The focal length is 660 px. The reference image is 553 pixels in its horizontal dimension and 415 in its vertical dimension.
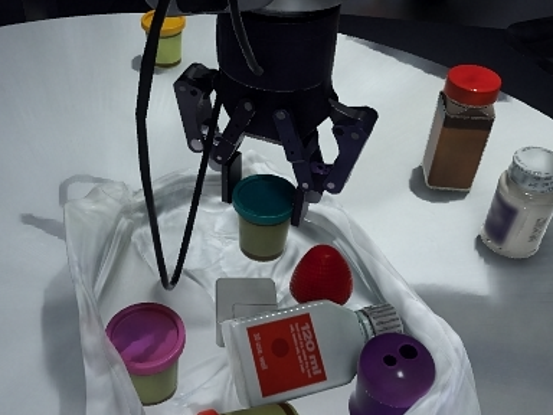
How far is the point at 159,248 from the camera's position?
37.7 centimetres

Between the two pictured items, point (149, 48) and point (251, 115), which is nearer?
point (149, 48)

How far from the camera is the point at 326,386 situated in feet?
1.383

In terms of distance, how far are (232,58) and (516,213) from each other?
0.269m

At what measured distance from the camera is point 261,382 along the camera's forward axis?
0.411 meters

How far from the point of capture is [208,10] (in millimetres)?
347

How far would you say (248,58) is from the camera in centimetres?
33.8

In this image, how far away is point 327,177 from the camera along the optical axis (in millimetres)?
449

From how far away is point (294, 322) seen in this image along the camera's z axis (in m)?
0.424

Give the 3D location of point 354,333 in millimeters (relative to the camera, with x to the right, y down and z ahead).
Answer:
(50, 82, 435)

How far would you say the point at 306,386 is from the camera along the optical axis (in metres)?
0.418

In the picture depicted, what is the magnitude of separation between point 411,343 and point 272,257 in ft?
0.480

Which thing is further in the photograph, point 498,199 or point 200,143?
point 498,199

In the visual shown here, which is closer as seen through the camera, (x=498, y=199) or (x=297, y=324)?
(x=297, y=324)

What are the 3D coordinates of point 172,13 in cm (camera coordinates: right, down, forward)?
(-5.5, -10.2, 34.0)

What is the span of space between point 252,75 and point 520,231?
0.270 metres

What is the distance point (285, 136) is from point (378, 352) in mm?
148
